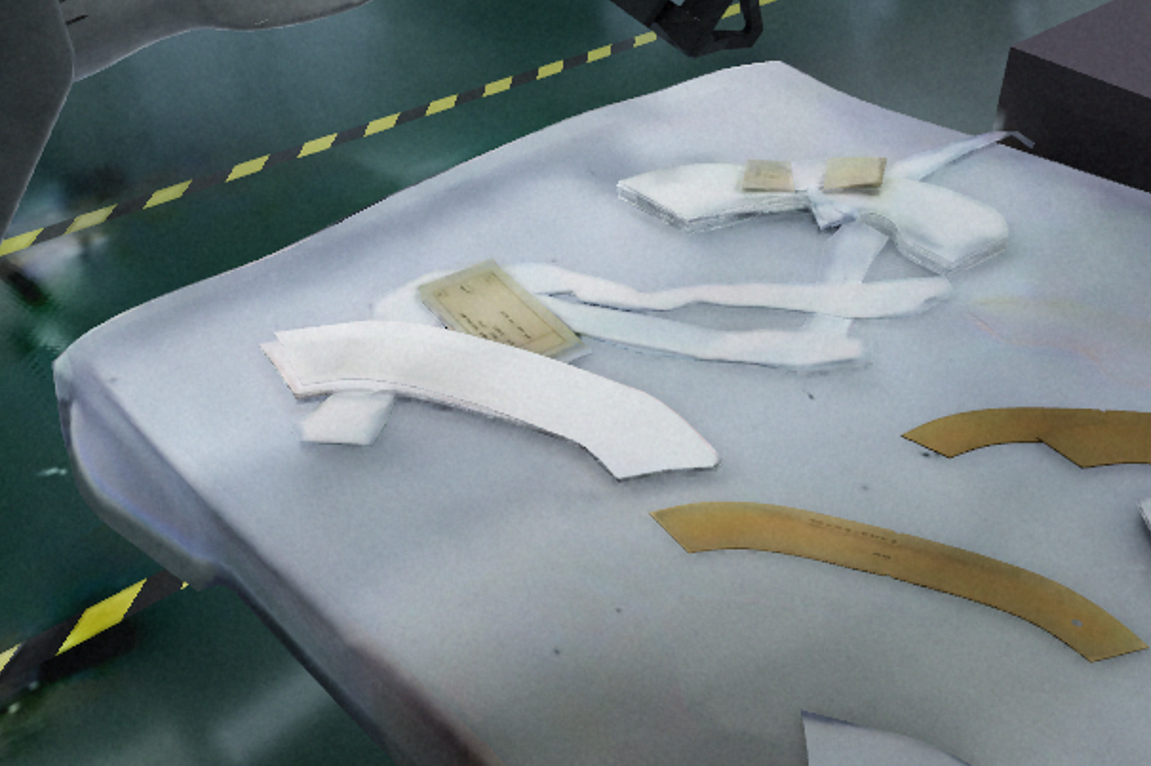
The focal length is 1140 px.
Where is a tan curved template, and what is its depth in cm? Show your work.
Position in the image: (752, 517)
Edge pixels: (667, 507), (1137, 635)
Size in the image = sqrt((1137 - 667)^2 + (635 - 507)^2) = 487 px
Real size: about 21.9 cm
Distance from the camera = focal length * real size / size in the image = 1140 * 21.9 / 487 = 51.3 cm
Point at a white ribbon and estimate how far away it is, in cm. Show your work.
Position in the image: (676, 341)
Edge pixels: (557, 319), (872, 359)
Size in the image = sqrt((872 - 557)^2 + (359 - 319)^2) = 318 px
Real size: about 18.3 cm
Distance from the camera = focal length * real size / size in the image = 1140 * 18.3 / 318 = 65.6 cm
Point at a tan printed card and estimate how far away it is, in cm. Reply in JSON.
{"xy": [495, 305], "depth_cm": 66.8}
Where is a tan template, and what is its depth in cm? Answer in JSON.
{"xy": [1077, 449], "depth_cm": 59.1}
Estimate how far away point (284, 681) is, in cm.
138.9
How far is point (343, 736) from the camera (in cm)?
133.4
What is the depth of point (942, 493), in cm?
56.7
